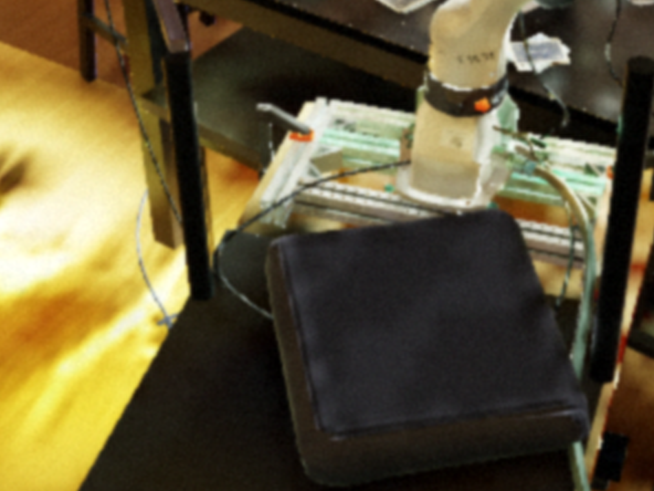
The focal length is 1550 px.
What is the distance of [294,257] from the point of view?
2.070 metres

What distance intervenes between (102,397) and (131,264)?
39.0 cm

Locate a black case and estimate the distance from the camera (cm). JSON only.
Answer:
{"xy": [456, 372], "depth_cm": 189.7}

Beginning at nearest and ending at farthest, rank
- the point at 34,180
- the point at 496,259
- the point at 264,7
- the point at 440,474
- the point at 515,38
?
the point at 440,474, the point at 496,259, the point at 515,38, the point at 264,7, the point at 34,180

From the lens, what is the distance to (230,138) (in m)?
2.909

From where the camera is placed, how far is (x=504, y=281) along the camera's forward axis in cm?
201.9

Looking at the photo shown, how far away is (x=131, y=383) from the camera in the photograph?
9.975 ft

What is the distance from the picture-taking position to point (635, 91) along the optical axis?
1.694 m

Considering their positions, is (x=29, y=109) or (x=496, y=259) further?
(x=29, y=109)

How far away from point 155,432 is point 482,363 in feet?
1.383

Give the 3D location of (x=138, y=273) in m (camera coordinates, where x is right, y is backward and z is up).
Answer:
(-0.399, -3.288, -0.059)

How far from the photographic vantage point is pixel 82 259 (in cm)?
332.5

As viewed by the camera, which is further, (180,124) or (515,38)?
(515,38)

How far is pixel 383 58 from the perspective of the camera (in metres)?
2.665

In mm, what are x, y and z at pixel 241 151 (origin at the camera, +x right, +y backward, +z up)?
(-159, -2906, 176)

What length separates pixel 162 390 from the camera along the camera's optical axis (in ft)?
6.597

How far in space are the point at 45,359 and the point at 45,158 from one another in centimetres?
66.6

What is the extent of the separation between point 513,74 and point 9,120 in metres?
1.600
